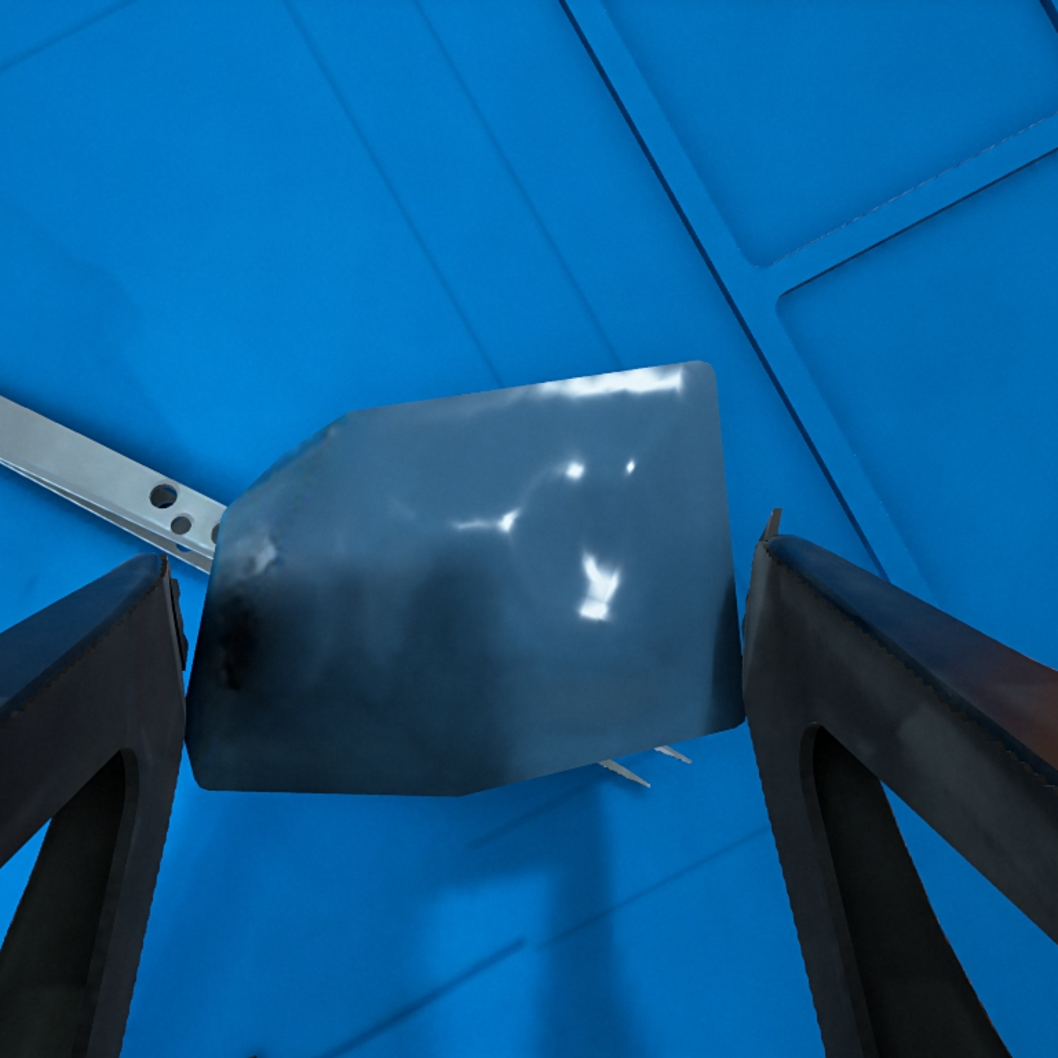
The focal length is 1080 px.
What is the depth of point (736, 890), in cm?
17.3
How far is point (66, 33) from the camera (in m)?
0.173
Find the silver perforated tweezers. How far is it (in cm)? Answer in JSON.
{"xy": [17, 441], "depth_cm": 16.7}
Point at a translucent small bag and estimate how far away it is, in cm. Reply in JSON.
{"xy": [474, 550], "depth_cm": 10.1}
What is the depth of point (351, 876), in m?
0.173
